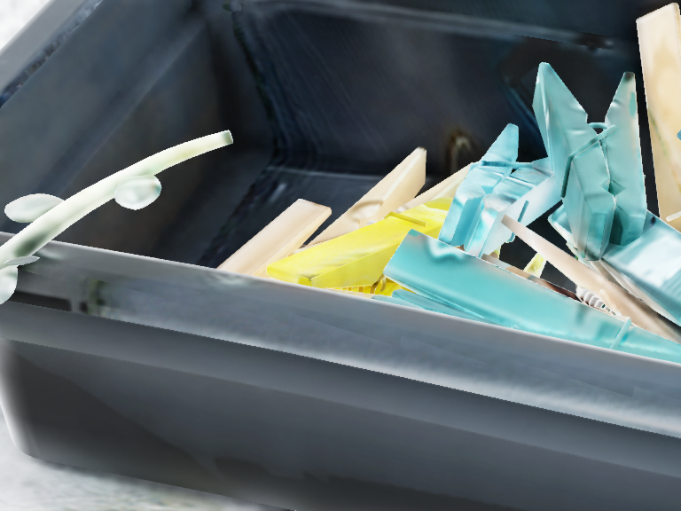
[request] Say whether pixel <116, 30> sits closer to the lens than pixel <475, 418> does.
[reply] no
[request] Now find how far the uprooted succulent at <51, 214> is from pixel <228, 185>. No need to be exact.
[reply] Best guess: 0.15 metres.
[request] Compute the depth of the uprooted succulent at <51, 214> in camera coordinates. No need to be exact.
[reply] Approximately 0.40 metres.
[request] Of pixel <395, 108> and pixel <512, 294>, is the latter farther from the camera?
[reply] no
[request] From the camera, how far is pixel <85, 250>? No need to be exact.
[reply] I'd say 0.42 metres.
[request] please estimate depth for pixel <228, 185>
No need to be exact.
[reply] 0.55 metres.
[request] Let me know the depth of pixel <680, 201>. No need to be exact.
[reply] 0.50 metres, roughly.
